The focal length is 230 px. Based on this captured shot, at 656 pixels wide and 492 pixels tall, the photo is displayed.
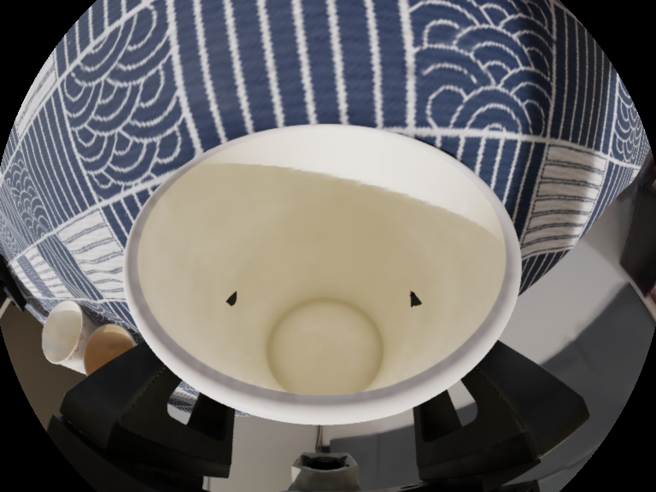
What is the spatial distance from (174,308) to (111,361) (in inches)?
1.05

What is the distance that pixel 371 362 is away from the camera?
9.7 cm

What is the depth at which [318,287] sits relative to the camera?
11.5cm

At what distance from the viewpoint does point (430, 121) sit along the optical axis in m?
0.068

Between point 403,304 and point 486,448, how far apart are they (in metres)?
0.060

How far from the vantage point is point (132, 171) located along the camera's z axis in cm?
7.3

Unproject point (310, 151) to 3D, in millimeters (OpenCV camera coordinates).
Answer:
(-6, -31, 73)

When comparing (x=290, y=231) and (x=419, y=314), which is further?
(x=290, y=231)

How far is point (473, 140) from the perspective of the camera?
72 mm

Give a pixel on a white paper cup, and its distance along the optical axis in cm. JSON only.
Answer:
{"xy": [82, 331], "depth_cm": 12.4}

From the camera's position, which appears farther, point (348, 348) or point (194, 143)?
point (348, 348)

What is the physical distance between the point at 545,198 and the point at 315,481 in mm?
191

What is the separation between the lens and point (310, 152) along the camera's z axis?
0.073m

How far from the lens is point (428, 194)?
0.062m

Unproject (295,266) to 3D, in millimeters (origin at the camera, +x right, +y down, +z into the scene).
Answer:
(-14, 9, 102)

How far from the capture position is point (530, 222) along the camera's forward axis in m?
0.096

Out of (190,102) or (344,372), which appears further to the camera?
(344,372)
